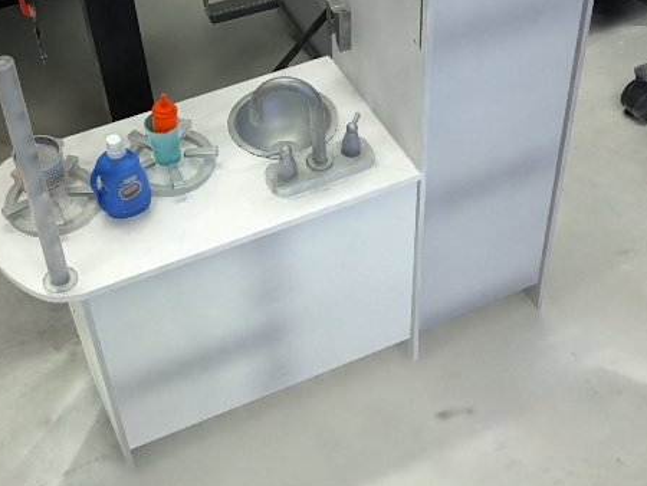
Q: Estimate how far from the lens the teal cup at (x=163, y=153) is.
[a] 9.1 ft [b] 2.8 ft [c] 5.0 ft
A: [c] 5.0 ft
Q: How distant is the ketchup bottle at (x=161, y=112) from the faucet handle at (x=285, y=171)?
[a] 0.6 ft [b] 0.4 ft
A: [a] 0.6 ft
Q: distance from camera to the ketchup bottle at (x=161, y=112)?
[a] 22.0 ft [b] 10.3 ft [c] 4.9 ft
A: [c] 4.9 ft
